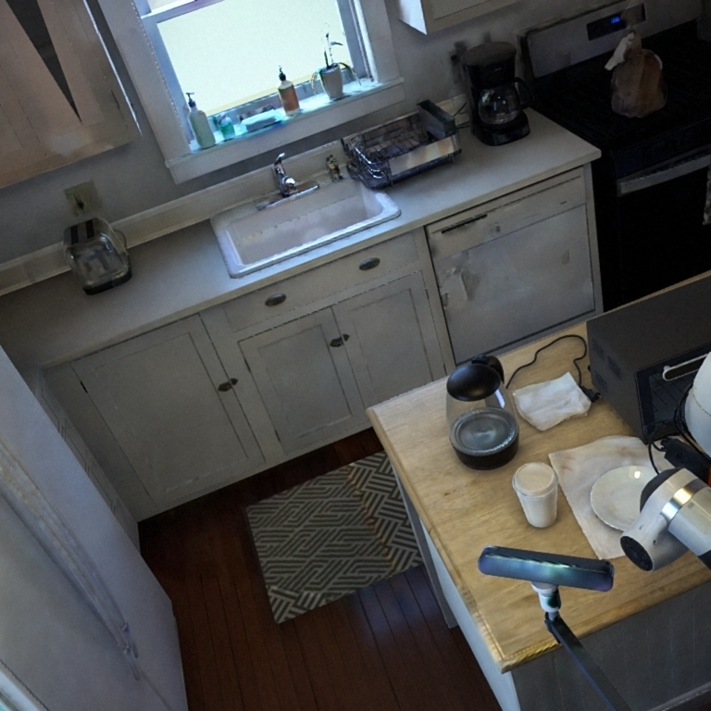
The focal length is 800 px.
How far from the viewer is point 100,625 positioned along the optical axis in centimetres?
199.6

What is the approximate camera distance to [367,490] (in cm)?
306.9

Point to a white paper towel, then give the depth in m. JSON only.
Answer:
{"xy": [569, 398], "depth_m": 1.869}

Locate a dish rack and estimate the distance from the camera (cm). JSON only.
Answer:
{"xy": [403, 155], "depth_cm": 289.8}

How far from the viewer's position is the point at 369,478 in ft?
10.225

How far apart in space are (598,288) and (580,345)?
1.261 m

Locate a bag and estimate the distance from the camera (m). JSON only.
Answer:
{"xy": [633, 96], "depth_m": 2.805}

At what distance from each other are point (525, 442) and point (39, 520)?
1080mm

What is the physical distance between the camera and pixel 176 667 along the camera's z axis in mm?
2511

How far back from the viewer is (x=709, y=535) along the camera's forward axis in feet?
4.034

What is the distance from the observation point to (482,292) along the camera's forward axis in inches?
119.32

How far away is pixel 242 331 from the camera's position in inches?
111.36

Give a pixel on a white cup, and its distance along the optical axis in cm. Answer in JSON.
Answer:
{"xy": [546, 509], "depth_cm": 157.9}

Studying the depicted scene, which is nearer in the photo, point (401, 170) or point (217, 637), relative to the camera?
point (217, 637)

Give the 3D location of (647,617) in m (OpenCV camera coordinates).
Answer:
(0.557, 0.498, 1.532)

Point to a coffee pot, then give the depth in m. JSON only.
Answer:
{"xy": [490, 105], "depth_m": 2.979}

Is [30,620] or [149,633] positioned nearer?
[30,620]

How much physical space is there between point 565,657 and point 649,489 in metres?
0.421

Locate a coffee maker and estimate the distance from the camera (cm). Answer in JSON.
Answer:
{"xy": [491, 67], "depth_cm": 290.1}

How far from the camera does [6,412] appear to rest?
1.938 meters

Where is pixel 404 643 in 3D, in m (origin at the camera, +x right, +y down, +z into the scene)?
(0.153, 0.905, 2.523)

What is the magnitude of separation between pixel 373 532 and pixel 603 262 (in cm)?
139.3

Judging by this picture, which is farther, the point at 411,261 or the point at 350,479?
the point at 350,479
